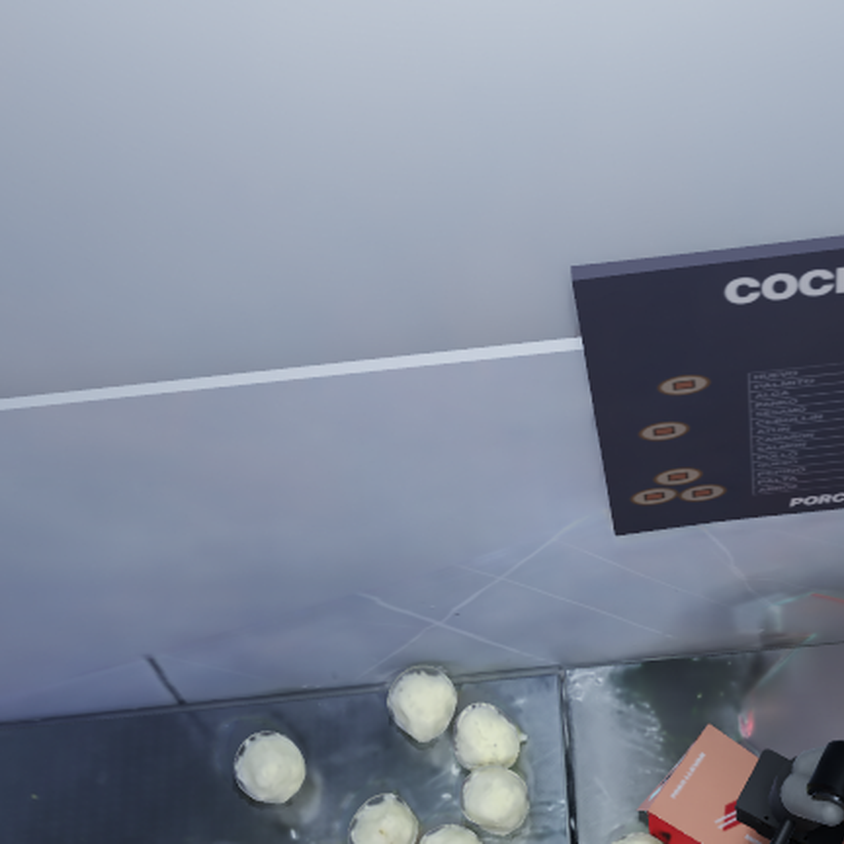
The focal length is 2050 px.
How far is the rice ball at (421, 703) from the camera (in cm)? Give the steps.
Actual size ≈ 7.1 cm
Edges: (398, 726), (447, 678)
Apparent size = √((447 − 398)² + (726 − 678)²) = 69 px
Distance = focal length × actual size / apparent size = 2050 × 7.1 / 69 = 210.9 cm
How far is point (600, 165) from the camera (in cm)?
144.9
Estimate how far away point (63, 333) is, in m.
1.576
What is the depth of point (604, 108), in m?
1.395
